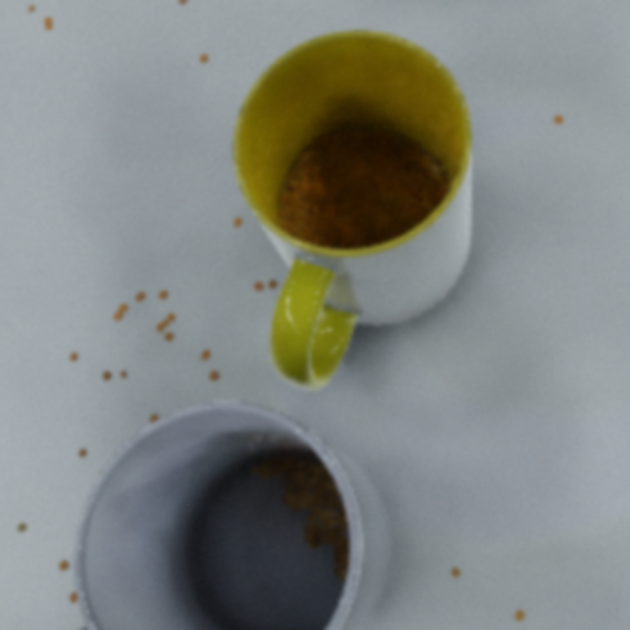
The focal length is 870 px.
Prompt: which is deeper the surface at [552, 287] or the surface at [67, 28]
A: the surface at [552, 287]
B: the surface at [67, 28]
Response: B: the surface at [67, 28]

Prompt: Could you tell me how far apart the white cup at pixel [359, 208] and the surface at [473, 357] really are?
A: 3.1 inches
B: 1.9 inches
C: 5.0 inches
D: 1.2 inches
Response: A: 3.1 inches

Prompt: Estimate depth: the white cup at pixel [359, 208].
A: 7.6 inches
B: 13.9 inches
Response: B: 13.9 inches

Prompt: Tell me the distance from the viewpoint to the surface at [97, 347].
A: 15.6 inches
B: 26.9 inches
Response: A: 15.6 inches

Prompt: the depth at the surface at [480, 275]?
A: 29.1 inches
B: 14.6 inches
Response: B: 14.6 inches

Prompt: At what distance from the camera does the surface at [465, 43] appear?
A: 50.2 inches
B: 15.7 inches
C: 8.8 inches
D: 28.1 inches
Response: B: 15.7 inches

Prompt: From this vantage point, how far off is the surface at [473, 357]?
A: 14.3 inches
B: 23.4 inches
Response: A: 14.3 inches

